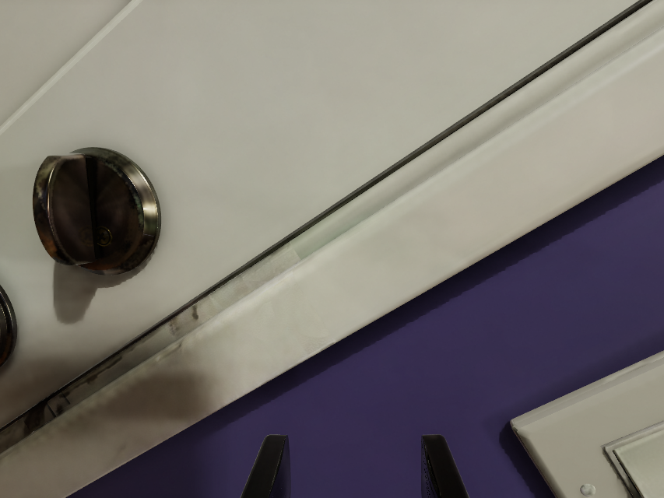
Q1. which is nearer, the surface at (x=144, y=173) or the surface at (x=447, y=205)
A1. the surface at (x=447, y=205)

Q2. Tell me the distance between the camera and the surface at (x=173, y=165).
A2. 7.3 inches

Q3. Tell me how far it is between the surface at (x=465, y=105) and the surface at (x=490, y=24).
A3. 1.2 inches

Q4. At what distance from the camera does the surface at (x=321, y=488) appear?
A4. 7.9 inches

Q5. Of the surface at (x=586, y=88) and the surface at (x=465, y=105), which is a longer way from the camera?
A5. the surface at (x=465, y=105)

